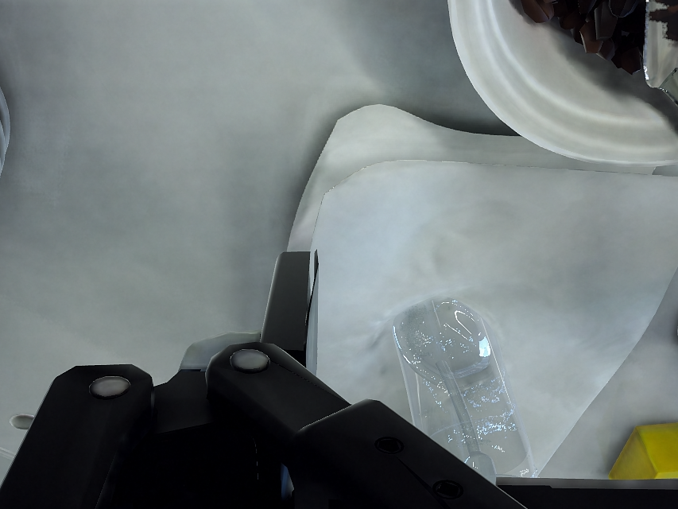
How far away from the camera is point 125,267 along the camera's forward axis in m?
0.37

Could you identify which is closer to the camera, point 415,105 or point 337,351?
point 415,105

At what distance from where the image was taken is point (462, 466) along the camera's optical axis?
0.299 ft

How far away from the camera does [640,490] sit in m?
0.10

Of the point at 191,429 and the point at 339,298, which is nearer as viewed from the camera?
the point at 191,429

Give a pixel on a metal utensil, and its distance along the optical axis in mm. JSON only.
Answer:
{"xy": [658, 63], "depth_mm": 259}

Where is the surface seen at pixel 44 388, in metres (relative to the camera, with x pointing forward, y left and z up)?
(0.429, 0.148, -0.067)

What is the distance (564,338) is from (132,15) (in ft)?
0.86

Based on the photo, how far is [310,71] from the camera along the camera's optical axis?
30.7cm

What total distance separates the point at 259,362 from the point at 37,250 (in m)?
0.27

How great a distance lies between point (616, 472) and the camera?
555mm

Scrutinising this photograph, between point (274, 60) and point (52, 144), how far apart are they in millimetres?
90

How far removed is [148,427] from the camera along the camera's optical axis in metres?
0.11

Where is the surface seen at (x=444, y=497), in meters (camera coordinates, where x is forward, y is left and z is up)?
(0.086, -0.010, -0.024)

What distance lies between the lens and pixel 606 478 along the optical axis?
57.3 centimetres

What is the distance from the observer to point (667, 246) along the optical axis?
0.38 m

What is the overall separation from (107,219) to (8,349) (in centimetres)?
10.1

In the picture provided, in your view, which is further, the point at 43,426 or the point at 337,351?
the point at 337,351
